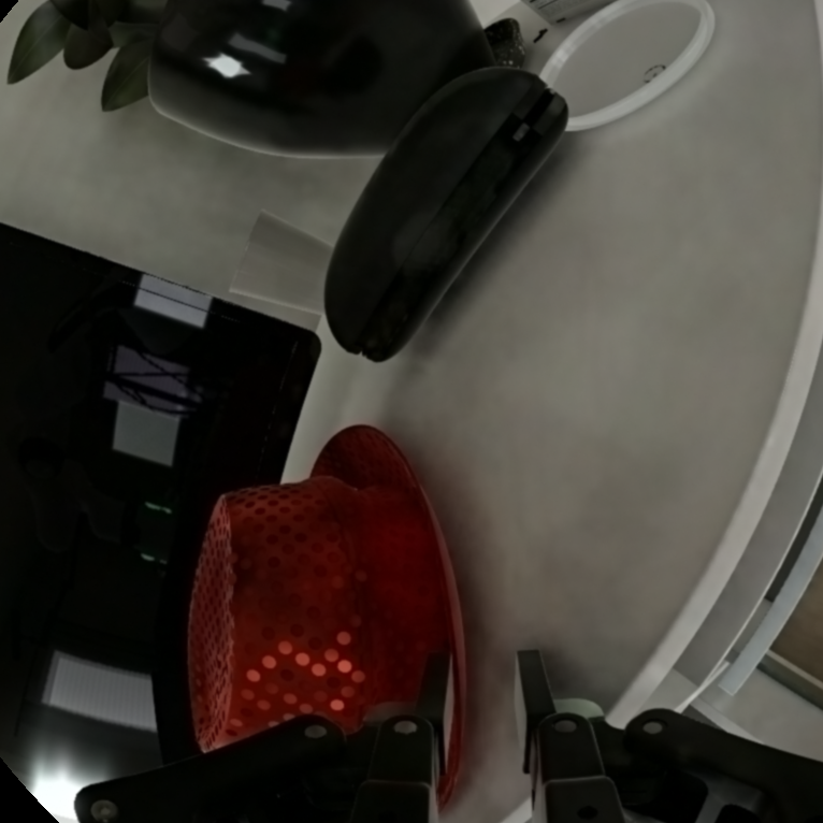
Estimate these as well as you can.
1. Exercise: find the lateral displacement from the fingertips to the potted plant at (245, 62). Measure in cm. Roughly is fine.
13 centimetres left
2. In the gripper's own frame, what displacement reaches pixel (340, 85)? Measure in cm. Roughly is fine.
8 centimetres left; 28 centimetres up; 5 centimetres forward
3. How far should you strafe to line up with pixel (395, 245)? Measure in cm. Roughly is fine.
4 centimetres left
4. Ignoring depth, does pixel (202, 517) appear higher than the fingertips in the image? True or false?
True
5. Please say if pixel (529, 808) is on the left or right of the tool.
Right
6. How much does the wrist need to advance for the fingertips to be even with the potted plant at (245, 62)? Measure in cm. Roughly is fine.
Roughly 1 centimetre
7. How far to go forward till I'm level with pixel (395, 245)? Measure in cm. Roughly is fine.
Roughly 4 centimetres
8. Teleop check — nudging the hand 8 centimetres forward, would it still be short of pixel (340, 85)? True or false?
False
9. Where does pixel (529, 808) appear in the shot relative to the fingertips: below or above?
Below
